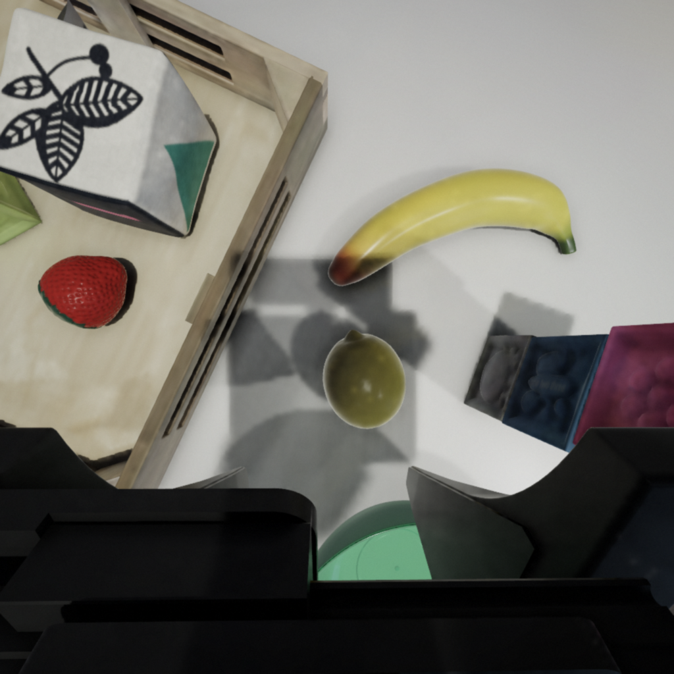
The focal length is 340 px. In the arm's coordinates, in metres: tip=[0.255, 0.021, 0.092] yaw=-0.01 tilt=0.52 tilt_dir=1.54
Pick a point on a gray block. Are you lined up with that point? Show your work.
Gray block: pixel (491, 365)
Where the gripper would land: (327, 425)
Offset right in the image ≈ 0.111 m
Offset up in the image ≈ 0.046 m
Image right, in the arm's axes = (cos(yaw), sin(yaw)) = (cos(-0.01), sin(-0.01)) = (1.000, -0.010)
Image up, in the arm's axes = (-sin(yaw), cos(yaw)) = (0.010, 1.000)
Move = offset right · image right + offset up · image up = 0.111 · (1.000, -0.010) + 0.046 · (0.010, 1.000) = (0.111, 0.045) m
Target = tip + move = (0.255, 0.021) + (0.111, 0.045) = (0.366, 0.066) m
Length of the move = √(0.111² + 0.045²) = 0.120 m
Lined up (within 0.02 m)? 0.120 ≥ 0.02, so no
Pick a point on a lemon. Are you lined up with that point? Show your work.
Lemon: pixel (378, 382)
Where the gripper would land: (327, 425)
Offset right in the image ≈ 0.030 m
Offset up in the image ≈ 0.038 m
Image right, in the arm's axes = (cos(yaw), sin(yaw)) = (cos(-0.01), sin(-0.01)) = (1.000, -0.010)
Image up, in the arm's axes = (-sin(yaw), cos(yaw)) = (0.010, 1.000)
Move = offset right · image right + offset up · image up = 0.030 · (1.000, -0.010) + 0.038 · (0.010, 1.000) = (0.030, 0.038) m
Target = tip + move = (0.255, 0.021) + (0.030, 0.038) = (0.285, 0.059) m
Length of the move = √(0.030² + 0.038²) = 0.048 m
Lined up (within 0.02 m)? 0.048 ≥ 0.02, so no
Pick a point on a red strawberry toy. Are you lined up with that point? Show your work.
Red strawberry toy: pixel (85, 295)
Where the gripper would land: (327, 425)
Offset right in the image ≈ -0.146 m
Offset up in the image ≈ 0.089 m
Image right, in the arm's axes = (cos(yaw), sin(yaw)) = (cos(-0.01), sin(-0.01)) = (1.000, -0.010)
Image up, in the arm's axes = (-sin(yaw), cos(yaw)) = (0.010, 1.000)
Move = offset right · image right + offset up · image up = -0.146 · (1.000, -0.010) + 0.089 · (0.010, 1.000) = (-0.145, 0.090) m
Target = tip + move = (0.255, 0.021) + (-0.145, 0.090) = (0.110, 0.111) m
Length of the move = √((-0.145)² + 0.090²) = 0.171 m
Lined up (within 0.02 m)? 0.171 ≥ 0.02, so no
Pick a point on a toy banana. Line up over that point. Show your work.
Toy banana: pixel (453, 205)
Where the gripper would land: (327, 425)
Offset right in the image ≈ 0.079 m
Offset up in the image ≈ 0.148 m
Image right, in the arm's axes = (cos(yaw), sin(yaw)) = (cos(-0.01), sin(-0.01)) = (1.000, -0.010)
Image up, in the arm's axes = (-sin(yaw), cos(yaw)) = (0.010, 1.000)
Move = offset right · image right + offset up · image up = 0.079 · (1.000, -0.010) + 0.148 · (0.010, 1.000) = (0.080, 0.147) m
Target = tip + move = (0.255, 0.021) + (0.080, 0.147) = (0.335, 0.168) m
Length of the move = √(0.080² + 0.147²) = 0.167 m
Lined up to begin with (within 0.02 m)? 0.167 ≥ 0.02, so no
